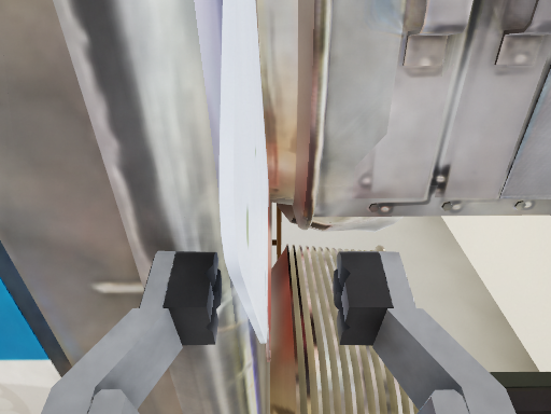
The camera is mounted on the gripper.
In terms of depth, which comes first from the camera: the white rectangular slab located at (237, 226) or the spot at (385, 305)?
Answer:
white rectangular slab located at (237, 226)
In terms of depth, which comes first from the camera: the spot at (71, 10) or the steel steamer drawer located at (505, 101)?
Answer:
spot at (71, 10)
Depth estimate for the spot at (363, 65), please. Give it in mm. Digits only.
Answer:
231
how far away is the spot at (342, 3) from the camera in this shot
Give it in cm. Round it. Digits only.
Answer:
21
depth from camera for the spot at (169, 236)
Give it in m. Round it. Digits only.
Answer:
0.10
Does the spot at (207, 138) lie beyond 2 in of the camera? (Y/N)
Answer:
Y
